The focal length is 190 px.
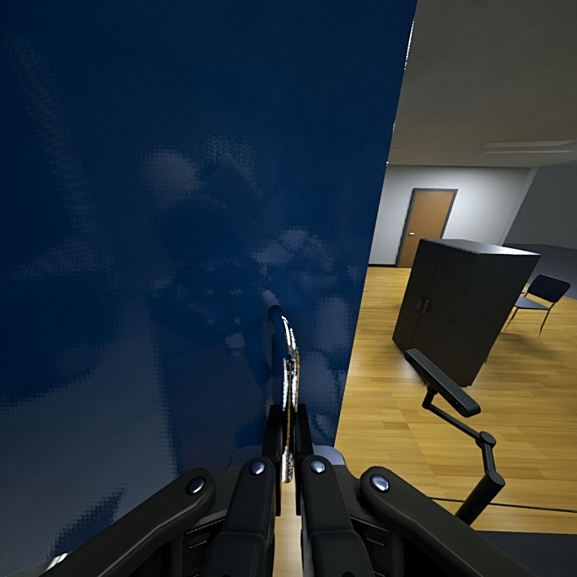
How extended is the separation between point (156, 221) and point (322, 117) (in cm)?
7.2

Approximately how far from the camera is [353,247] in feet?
0.323

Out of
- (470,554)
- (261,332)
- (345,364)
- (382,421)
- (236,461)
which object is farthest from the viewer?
(382,421)

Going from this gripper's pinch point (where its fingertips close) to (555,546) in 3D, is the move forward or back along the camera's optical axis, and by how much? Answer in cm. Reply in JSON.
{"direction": "forward", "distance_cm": 41.2}

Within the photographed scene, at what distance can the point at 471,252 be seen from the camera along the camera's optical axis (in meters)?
1.457

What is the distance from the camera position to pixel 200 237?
76mm

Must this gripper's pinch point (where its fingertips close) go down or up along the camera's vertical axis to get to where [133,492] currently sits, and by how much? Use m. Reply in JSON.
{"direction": "down", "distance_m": 0.048}

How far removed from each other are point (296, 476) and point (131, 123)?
0.130m

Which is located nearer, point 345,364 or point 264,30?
point 264,30

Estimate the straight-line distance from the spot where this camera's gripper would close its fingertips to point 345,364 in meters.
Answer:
0.051

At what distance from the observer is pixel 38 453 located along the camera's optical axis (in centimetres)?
9.0

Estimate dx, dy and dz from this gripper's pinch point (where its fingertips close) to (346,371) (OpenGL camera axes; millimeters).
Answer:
(40, 18, -26)

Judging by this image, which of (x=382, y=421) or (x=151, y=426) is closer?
(x=151, y=426)

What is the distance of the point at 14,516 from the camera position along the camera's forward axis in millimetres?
98

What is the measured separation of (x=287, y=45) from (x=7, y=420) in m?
0.176

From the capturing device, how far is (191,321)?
0.087m

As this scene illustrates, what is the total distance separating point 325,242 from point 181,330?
0.078 metres

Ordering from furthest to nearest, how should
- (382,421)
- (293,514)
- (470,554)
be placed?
(382,421) → (293,514) → (470,554)

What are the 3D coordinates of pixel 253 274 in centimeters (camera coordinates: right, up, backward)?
(-1.6, 0.6, -8.8)

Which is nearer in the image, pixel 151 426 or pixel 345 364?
pixel 151 426

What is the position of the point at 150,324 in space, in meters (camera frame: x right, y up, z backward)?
(-0.058, -0.015, -0.083)

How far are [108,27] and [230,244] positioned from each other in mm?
62

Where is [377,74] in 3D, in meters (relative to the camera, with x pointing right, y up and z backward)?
(0.033, 0.080, -0.073)

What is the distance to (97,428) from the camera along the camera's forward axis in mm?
94

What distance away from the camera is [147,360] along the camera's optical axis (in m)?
0.088

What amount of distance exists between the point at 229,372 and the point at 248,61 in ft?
0.413

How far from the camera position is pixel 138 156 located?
62 millimetres
